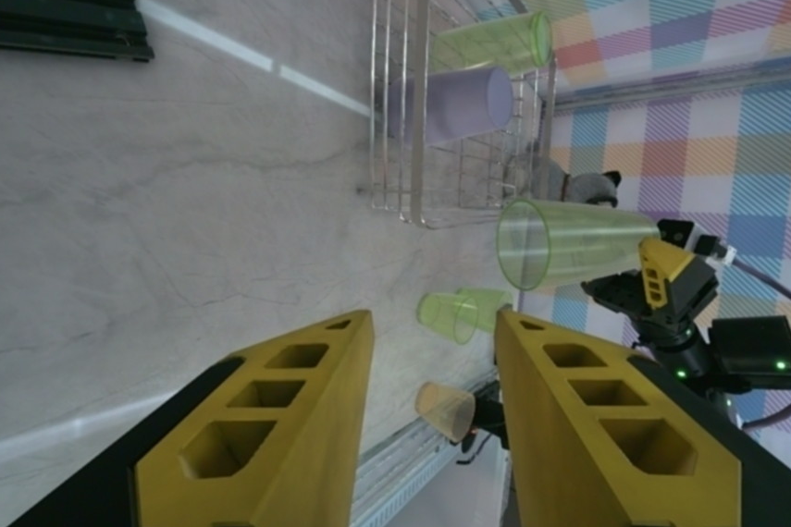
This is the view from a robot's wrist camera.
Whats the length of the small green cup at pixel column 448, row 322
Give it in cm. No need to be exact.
10 centimeters
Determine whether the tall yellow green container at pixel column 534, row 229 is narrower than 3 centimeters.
no
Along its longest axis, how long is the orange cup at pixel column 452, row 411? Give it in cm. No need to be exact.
10 centimeters
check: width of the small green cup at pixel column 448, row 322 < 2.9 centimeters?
no
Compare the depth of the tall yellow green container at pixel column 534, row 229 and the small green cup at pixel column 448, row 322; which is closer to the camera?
the tall yellow green container
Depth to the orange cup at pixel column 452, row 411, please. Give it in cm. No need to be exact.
48 centimeters
